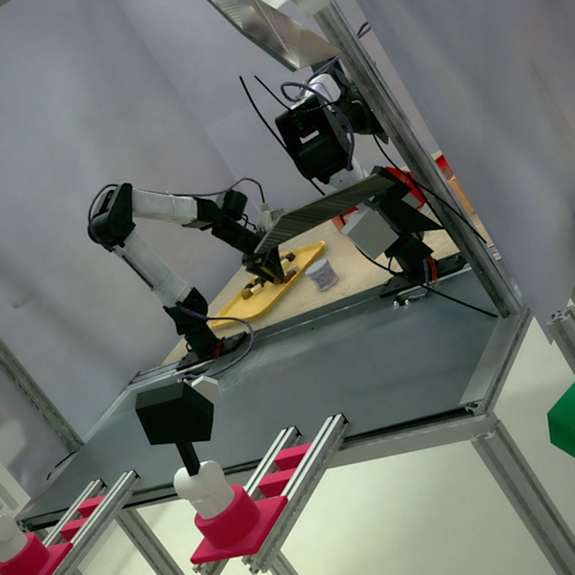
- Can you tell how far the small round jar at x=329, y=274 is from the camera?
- Approx. 2.39 m
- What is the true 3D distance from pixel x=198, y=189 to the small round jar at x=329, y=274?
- Approx. 0.78 m
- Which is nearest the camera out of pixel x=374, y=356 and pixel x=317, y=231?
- Pixel x=374, y=356
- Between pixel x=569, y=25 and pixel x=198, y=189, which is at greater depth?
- Pixel x=198, y=189
